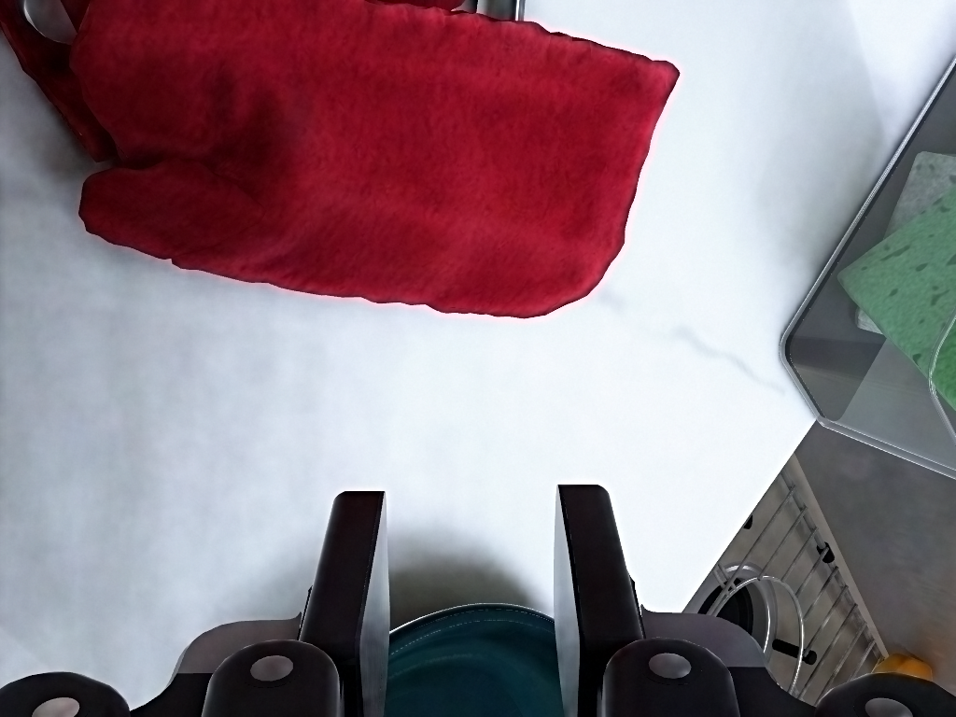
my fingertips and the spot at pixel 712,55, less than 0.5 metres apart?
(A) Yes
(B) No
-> (A) Yes
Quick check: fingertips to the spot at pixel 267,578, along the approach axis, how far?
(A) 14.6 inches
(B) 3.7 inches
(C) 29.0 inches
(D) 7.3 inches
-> (B) 3.7 inches
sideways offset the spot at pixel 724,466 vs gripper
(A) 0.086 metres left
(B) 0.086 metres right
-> (B) 0.086 metres right
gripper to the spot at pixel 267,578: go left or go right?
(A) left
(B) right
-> (A) left
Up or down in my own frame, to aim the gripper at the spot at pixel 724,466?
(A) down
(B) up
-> (A) down
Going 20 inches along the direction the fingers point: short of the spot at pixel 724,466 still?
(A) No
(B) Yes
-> (A) No
